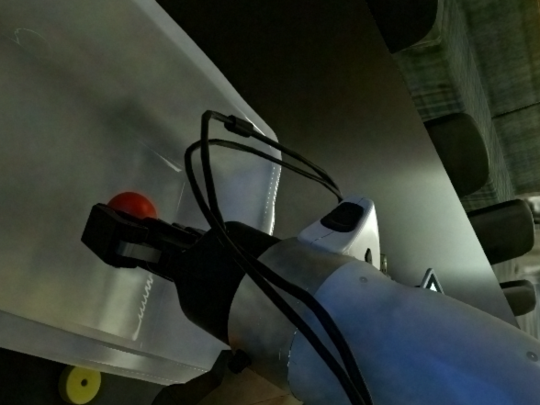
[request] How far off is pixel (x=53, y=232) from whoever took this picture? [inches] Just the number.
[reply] 17.2
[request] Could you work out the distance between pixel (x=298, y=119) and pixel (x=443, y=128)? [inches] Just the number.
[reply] 41.0
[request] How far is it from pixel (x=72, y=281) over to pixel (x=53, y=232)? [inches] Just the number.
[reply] 1.7
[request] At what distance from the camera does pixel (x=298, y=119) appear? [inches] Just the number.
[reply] 31.9
